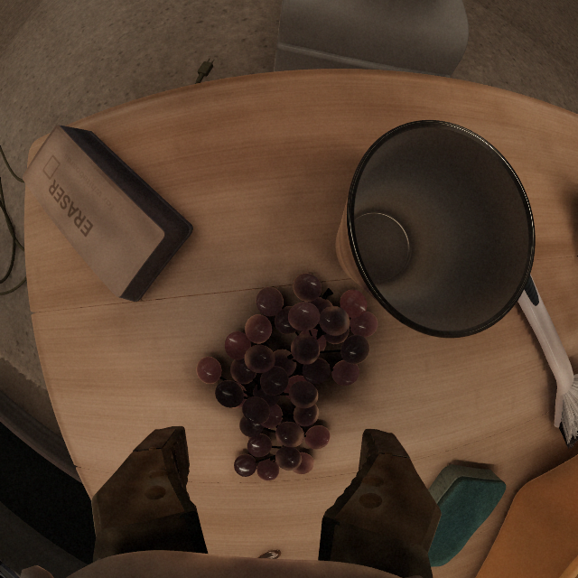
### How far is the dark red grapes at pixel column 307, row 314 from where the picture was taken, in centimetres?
15.7 cm

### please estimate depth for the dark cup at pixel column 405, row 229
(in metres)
0.179 m

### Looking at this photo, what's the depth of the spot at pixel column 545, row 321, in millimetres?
170 mm

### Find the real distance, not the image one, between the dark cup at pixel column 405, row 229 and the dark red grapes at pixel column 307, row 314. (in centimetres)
8.5 cm

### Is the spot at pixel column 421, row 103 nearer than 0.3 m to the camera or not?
Yes

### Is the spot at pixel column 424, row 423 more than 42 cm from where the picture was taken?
No

